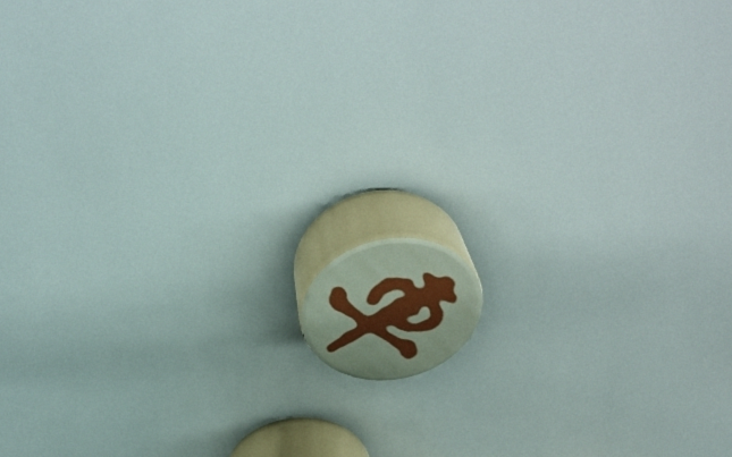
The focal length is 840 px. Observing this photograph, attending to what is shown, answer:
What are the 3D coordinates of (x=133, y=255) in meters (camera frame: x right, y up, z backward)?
(-0.033, -0.004, -0.119)

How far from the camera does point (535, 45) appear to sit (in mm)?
110

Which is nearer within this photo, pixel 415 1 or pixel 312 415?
pixel 415 1

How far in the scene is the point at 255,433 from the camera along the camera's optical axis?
0.138 metres

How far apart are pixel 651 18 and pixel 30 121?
80 millimetres

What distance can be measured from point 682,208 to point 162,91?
7.6cm

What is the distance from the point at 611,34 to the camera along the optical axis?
110 mm

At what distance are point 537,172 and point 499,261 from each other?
1.5 centimetres

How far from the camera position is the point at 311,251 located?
0.113m

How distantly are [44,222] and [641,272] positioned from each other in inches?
3.49

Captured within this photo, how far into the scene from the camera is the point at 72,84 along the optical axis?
0.103 m

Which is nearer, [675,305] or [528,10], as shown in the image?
[528,10]

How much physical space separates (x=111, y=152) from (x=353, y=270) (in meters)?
0.035

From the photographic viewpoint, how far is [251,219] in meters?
0.118

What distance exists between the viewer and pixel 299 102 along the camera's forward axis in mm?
109

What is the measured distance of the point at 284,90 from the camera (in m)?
0.108

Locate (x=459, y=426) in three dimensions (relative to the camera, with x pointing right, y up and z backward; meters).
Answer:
(0.016, -0.034, -0.147)

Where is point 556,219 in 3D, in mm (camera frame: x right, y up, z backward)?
(27, 1, -125)

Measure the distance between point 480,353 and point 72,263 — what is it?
0.065 meters

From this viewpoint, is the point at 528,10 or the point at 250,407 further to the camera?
the point at 250,407

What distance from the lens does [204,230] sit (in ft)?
0.387
